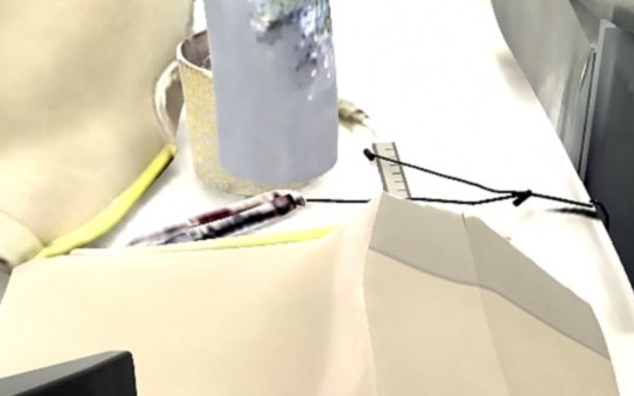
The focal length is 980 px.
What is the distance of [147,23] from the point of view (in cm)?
66.4

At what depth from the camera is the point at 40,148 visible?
609 millimetres

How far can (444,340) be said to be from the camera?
0.404 m

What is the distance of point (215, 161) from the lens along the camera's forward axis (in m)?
0.623

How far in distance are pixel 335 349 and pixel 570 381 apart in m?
0.112

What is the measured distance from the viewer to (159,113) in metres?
0.668

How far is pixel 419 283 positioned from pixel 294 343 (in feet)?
0.205

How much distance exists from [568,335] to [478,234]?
0.210 feet

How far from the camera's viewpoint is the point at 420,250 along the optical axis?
1.466 feet

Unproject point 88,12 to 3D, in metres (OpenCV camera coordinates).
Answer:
(-0.146, -0.118, 0.643)

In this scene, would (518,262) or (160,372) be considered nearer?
(160,372)

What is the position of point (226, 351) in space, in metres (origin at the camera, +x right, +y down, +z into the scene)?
(-0.039, 0.067, 0.425)

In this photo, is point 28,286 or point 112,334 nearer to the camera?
point 112,334

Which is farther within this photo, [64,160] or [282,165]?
[64,160]

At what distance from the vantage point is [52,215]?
1.865ft

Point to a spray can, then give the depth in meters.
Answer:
(273,105), 0.306 meters

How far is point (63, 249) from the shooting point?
550 millimetres

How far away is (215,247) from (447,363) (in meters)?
0.198
